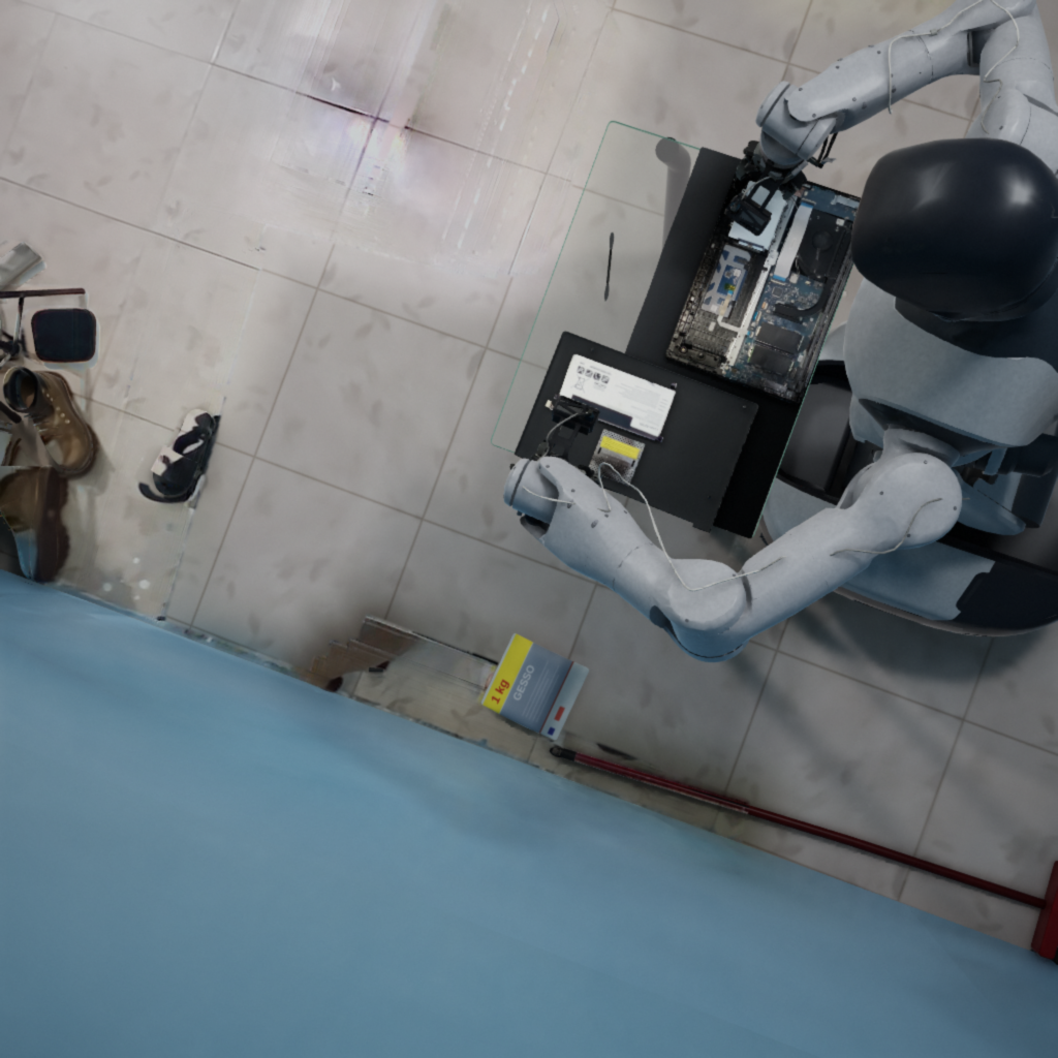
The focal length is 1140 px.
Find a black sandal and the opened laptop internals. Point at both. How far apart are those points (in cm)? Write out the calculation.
Black sandal: pixel (168, 478), depth ≈ 280.7 cm
Opened laptop internals: pixel (792, 354), depth ≈ 197.7 cm
Offset in the image plane ≈ 135.1 cm
Depth offset = 280.7 - 197.7 = 83.0 cm
Distance = √(offset in the image plane² + depth offset²) = √(135.1² + 83.0²) = 158.6 cm
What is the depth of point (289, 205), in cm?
287.9
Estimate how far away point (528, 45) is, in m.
2.843
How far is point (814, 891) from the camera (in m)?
2.442
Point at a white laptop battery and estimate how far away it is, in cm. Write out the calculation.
Pixel: (597, 387)
Edges: (563, 382), (668, 412)
Apparent span = √((668 - 563)² + (412 - 382)²) = 109 px
Real span ≈ 19.2 cm
Depth = focal length · real span / apparent span = 1140 · 19.2 / 109 = 200.8 cm
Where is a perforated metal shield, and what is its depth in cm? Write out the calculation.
Pixel: (623, 454)
Edges: (596, 449), (637, 465)
Apparent span = √((637 - 596)² + (465 - 449)²) = 44 px
Real span ≈ 7.7 cm
Depth = focal length · real span / apparent span = 1140 · 7.7 / 44 = 199.5 cm
